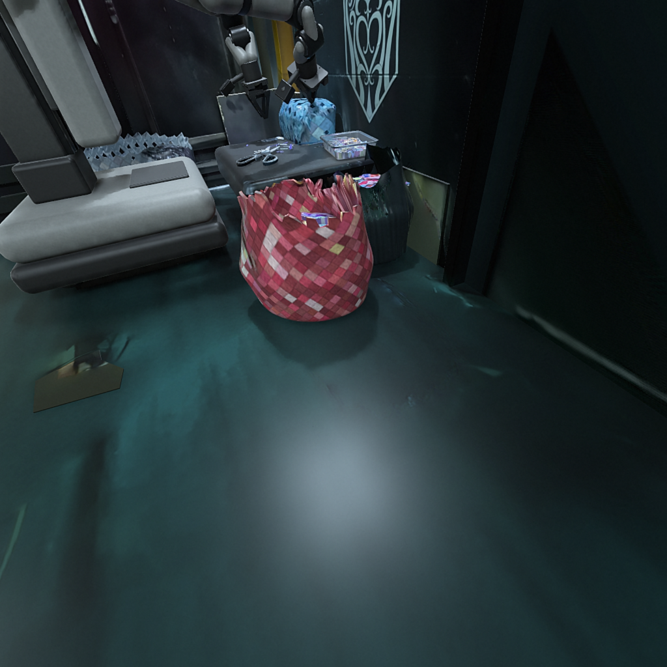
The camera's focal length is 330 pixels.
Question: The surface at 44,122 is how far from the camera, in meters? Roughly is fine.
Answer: 0.75

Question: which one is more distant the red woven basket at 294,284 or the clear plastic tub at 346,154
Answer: clear plastic tub

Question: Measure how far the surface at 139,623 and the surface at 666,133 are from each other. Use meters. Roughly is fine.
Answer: 0.78

